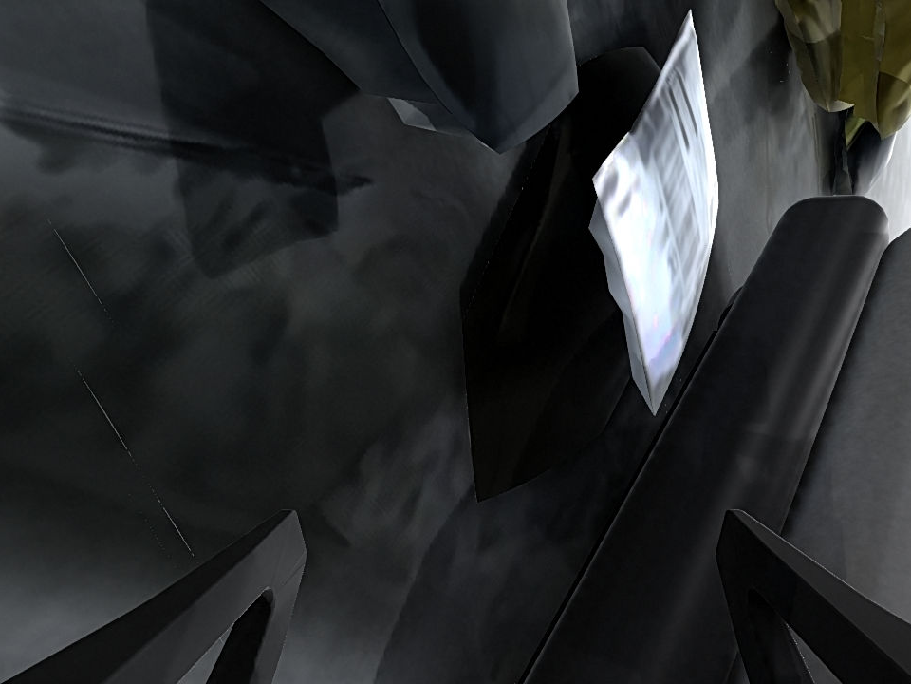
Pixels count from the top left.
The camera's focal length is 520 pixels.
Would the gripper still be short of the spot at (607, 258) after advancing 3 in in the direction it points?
Yes
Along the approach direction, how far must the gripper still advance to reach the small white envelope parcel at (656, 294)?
Roughly 5.2 in
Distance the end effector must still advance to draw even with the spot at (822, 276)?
Roughly 8.3 in
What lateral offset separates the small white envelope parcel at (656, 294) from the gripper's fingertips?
2.5 in right
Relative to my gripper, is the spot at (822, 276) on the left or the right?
Right
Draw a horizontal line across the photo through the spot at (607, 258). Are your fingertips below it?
Yes
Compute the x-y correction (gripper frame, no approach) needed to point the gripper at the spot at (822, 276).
7.2 in right, then 0.7 in down
